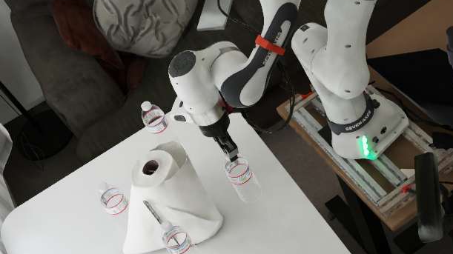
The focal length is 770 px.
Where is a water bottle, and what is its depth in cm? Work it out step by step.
Location: (151, 118)
Endpoints: (149, 132), (168, 121)
Apparent span = sqrt((168 - 149)**2 + (132 - 121)**2) = 22 px
Real span ~ 6.2 cm
Depth = focal length * real span / apparent span = 770 * 6.2 / 22 = 217.0 cm
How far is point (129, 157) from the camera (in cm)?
236.1
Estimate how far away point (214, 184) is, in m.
2.211
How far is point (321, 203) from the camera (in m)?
2.981
